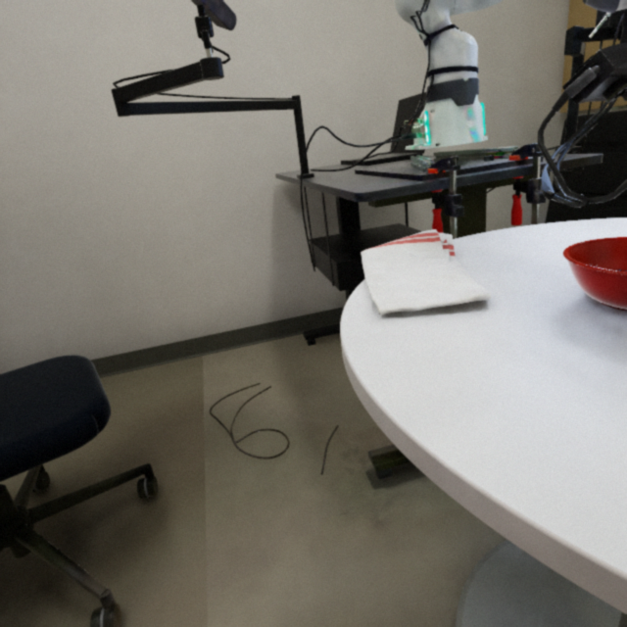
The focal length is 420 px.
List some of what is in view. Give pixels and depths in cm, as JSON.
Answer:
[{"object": "white towel", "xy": [428, 281], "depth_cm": 62.0}]

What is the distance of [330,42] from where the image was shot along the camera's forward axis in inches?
73.56

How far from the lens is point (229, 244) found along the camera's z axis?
2.06 m

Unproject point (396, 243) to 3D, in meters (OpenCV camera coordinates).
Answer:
(0.146, -0.124, 0.749)

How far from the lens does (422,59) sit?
6.518 feet

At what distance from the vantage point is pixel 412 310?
537 mm

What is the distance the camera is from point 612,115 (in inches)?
69.78

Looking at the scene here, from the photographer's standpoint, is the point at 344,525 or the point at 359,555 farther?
the point at 344,525

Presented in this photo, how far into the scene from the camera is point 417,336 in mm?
485

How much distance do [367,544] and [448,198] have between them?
85.8 centimetres

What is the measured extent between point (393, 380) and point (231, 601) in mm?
873

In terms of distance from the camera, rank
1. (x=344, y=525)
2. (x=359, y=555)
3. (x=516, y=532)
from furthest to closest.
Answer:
1. (x=344, y=525)
2. (x=359, y=555)
3. (x=516, y=532)

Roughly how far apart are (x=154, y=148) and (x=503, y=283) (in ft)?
5.58

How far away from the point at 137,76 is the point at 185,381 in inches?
55.20

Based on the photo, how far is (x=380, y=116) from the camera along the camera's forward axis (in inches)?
79.80

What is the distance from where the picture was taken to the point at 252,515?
1201mm

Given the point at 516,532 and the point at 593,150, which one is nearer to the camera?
the point at 516,532

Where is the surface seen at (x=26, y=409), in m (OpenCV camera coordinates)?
(-0.651, 0.219, 0.965)
